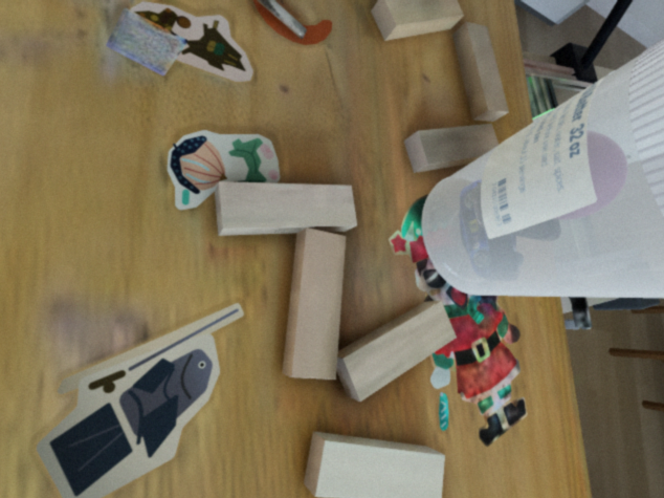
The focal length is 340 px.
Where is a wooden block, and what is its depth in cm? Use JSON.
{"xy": [249, 217], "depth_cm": 16.8}
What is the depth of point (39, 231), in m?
0.146
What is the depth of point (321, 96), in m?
0.216
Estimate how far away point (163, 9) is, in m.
0.186
